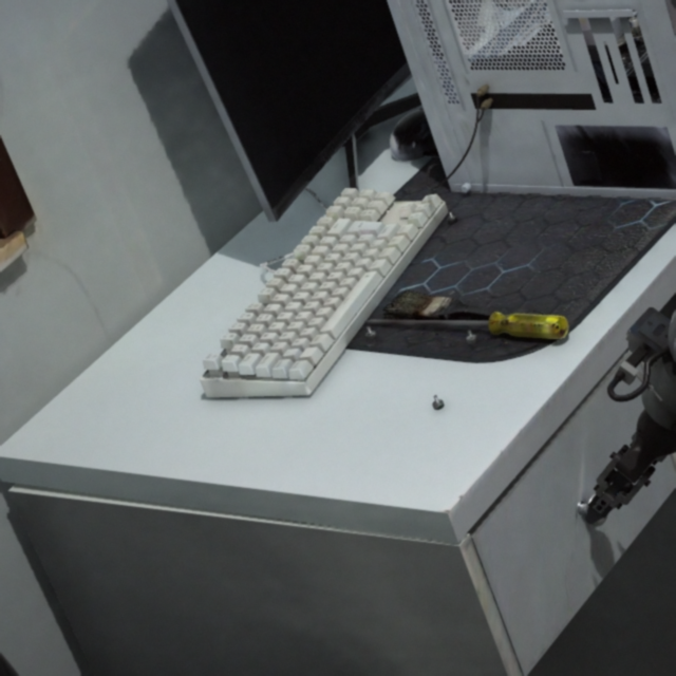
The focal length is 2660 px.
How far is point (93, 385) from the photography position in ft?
9.305

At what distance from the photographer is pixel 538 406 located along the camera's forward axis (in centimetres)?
250.3

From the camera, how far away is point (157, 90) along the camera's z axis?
2957 millimetres

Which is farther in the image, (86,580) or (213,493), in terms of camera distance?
(86,580)

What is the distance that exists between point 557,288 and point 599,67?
25.4 centimetres

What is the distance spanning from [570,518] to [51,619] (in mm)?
635

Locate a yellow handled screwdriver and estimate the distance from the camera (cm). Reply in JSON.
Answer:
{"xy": [507, 324], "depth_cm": 261.3}

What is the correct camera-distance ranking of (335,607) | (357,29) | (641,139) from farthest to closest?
1. (357,29)
2. (641,139)
3. (335,607)

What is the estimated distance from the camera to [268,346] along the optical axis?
8.878ft

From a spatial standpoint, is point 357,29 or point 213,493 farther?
point 357,29

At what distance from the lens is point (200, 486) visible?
258.9cm

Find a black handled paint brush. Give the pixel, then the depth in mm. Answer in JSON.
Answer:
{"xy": [428, 307], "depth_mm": 2715}

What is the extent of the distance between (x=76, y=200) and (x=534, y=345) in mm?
566

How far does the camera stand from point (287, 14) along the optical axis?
2905mm

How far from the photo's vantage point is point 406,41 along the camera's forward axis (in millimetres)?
2867

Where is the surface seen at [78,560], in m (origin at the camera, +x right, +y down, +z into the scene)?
(-0.271, 0.232, 2.779)

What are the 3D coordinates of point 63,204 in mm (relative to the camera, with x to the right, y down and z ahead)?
(-294, -143, 2853)

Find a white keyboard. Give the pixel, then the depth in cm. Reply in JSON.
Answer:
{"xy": [297, 322], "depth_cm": 273.1}

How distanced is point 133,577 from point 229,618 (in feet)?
0.397

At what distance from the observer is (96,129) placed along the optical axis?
2.886 m
